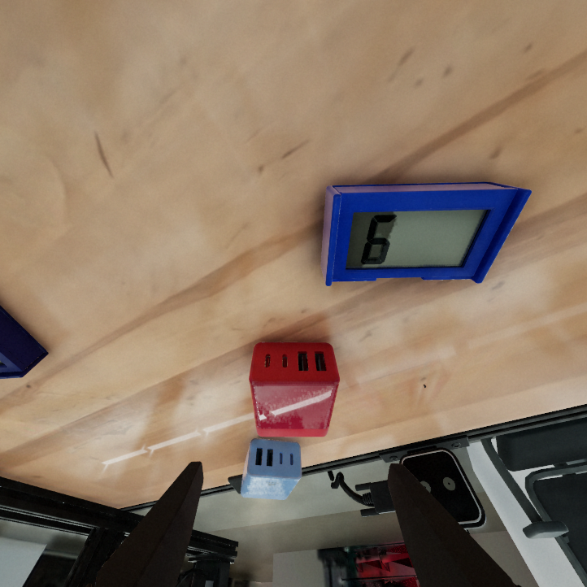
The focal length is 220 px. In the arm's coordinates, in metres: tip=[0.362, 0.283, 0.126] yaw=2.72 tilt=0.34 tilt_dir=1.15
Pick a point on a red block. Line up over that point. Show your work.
Red block: at (290, 391)
Where the gripper would land: (294, 394)
Error right in the image ≈ -0.001 m
Error up in the image ≈ 0.003 m
Image right, in the arm's axes = (cos(yaw), sin(yaw)) = (cos(2.72), sin(2.72)) = (-0.912, 0.409)
Image up, in the arm's axes = (-sin(yaw), cos(yaw)) = (-0.409, -0.912)
Move = error right × image right + error up × image up = -0.001 × (-0.912, 0.409) + 0.003 × (-0.409, -0.912) = (0.000, -0.003) m
New position = tip + move = (0.362, 0.283) + (0.000, -0.003) = (0.362, 0.280) m
Distance to move = √(0.000² + (-0.003)²) = 0.003 m
Already lined up (within 0.02 m)? 0.003 < 0.02, so yes
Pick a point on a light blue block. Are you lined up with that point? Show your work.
Light blue block: at (281, 473)
Where the gripper would land: (294, 394)
Error right in the image ≈ -0.007 m
Error up in the image ≈ -0.118 m
Image right, in the arm's axes = (cos(yaw), sin(yaw)) = (cos(2.72), sin(2.72)) = (-0.912, 0.409)
Image up, in the arm's axes = (-sin(yaw), cos(yaw)) = (-0.409, -0.912)
Move = error right × image right + error up × image up = -0.007 × (-0.912, 0.409) + (-0.118) × (-0.409, -0.912) = (0.055, 0.105) m
New position = tip + move = (0.362, 0.283) + (0.055, 0.105) = (0.417, 0.388) m
Distance to move = √(0.055² + 0.105²) = 0.119 m
Lined up (within 0.02 m)? 0.119 ≥ 0.02, so no
